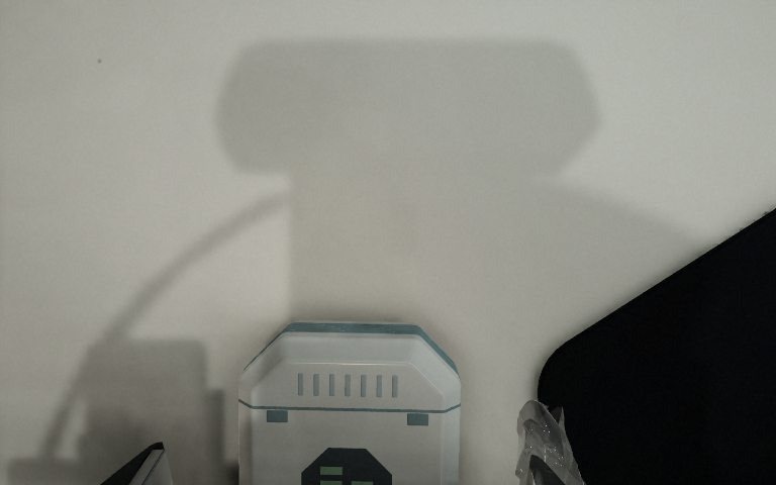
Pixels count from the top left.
In a straight line, how far is the spot at pixel <72, 277> from the fingertips, in inches? No need to be exact. Answer in JSON. Answer: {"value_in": 3}
0.71 in forward along the gripper axis — would that still leave it short of the spot at pixel <25, 318>? Answer in JSON. Answer: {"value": true}
The spot at pixel <624, 394> — depth, in inches? No need to be exact. Answer in JSON. Answer: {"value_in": 5}
Sighting down the gripper, is the spot at pixel <25, 318> within 1 in of that line? Answer in JSON. Answer: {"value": false}
Lateral offset direction of the spot at pixel <624, 394> relative to the TCP: left or right? Answer in JSON. Answer: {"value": "right"}
